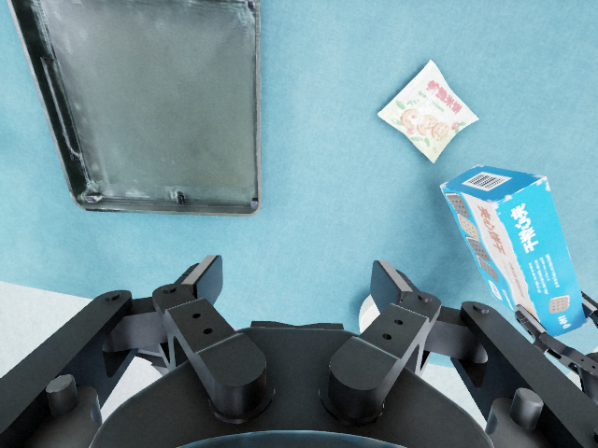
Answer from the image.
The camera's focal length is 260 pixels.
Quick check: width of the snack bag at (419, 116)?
4.0 in.
